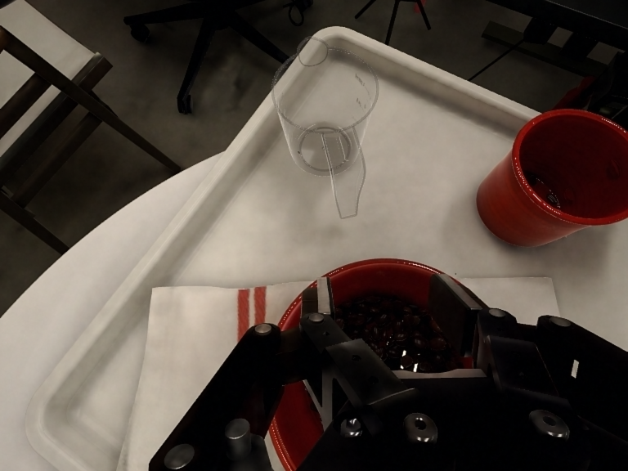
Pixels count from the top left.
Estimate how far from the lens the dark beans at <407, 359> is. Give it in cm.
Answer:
Maybe 24.7 cm.
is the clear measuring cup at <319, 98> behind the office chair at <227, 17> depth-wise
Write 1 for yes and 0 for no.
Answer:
0
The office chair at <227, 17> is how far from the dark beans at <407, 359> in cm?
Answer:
I'd say 132.6 cm.
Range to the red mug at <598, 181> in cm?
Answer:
Somewhere near 26.5 cm.
